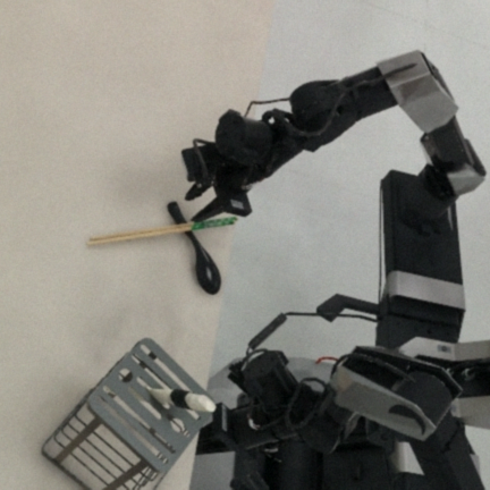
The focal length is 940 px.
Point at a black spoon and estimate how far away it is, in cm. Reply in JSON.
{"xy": [211, 280], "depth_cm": 142.3}
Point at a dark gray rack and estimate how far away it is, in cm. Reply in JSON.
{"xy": [177, 438], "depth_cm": 108.5}
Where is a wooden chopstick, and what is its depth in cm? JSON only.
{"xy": [224, 220], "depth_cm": 147.4}
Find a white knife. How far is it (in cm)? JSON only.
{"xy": [185, 398], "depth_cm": 103.9}
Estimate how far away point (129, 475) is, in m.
1.117
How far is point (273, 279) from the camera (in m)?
2.459
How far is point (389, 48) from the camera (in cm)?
304.9
